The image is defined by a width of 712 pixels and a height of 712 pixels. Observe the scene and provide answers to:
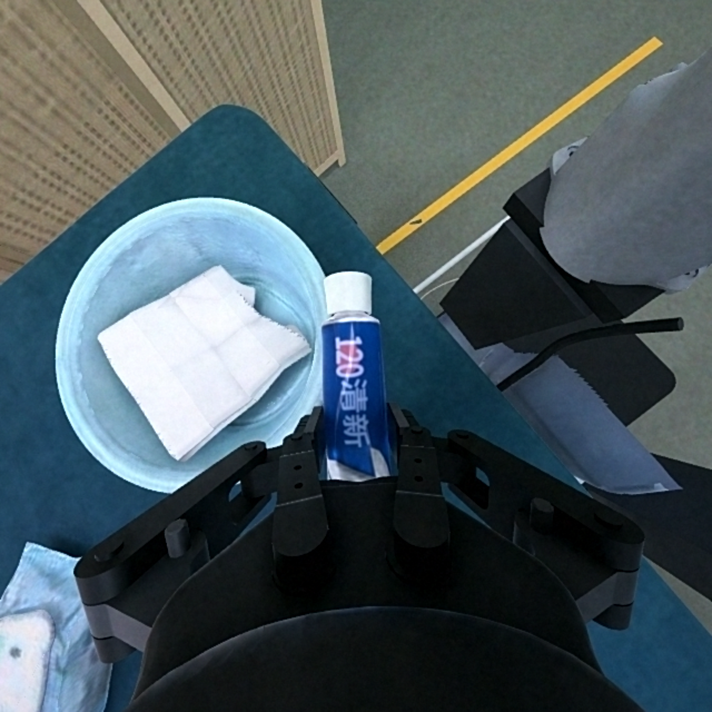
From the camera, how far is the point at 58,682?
0.235 meters

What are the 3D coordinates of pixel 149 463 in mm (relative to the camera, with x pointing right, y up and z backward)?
(-179, -93, -213)

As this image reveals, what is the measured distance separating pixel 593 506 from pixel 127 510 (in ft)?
1.423

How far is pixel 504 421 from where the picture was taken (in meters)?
0.266

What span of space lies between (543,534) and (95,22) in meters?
0.939

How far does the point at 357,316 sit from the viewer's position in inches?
5.39

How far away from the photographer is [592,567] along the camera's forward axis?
57 mm

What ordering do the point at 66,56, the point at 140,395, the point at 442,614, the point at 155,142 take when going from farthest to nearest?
the point at 155,142 > the point at 66,56 > the point at 140,395 > the point at 442,614

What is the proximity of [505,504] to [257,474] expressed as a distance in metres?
0.091

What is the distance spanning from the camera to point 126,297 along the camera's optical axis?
0.847 feet

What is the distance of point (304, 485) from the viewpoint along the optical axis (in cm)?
7.2

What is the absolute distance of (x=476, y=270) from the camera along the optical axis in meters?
0.388

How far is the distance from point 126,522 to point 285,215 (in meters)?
0.420

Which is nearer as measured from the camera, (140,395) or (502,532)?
(502,532)

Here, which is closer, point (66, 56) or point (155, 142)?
point (66, 56)

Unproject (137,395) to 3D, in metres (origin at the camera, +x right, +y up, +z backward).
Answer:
(-0.204, -0.037, -0.230)

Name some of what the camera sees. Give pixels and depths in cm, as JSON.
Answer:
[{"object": "toothpaste tube", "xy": [345, 439], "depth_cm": 13.6}, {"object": "white towel", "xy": [211, 325], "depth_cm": 25.9}]

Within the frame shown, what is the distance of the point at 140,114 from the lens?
58.0 cm
